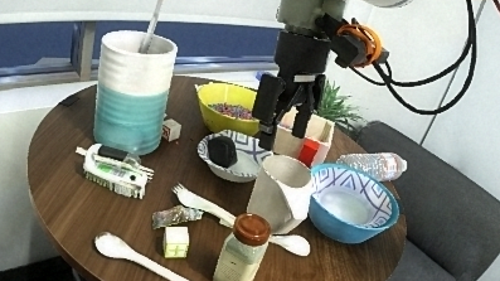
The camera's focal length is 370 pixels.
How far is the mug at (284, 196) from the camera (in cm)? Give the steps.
True size ≈ 8.6 cm
Edge pixels: (254, 187), (308, 204)
Apparent size = sqrt((308 - 254)^2 + (204 - 187)^2) = 57 px
Depth = focal length * true size / apparent size = 370 * 8.6 / 57 = 55.8 cm
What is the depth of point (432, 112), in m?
0.40
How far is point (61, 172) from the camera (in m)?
0.53
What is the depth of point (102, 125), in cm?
59.9
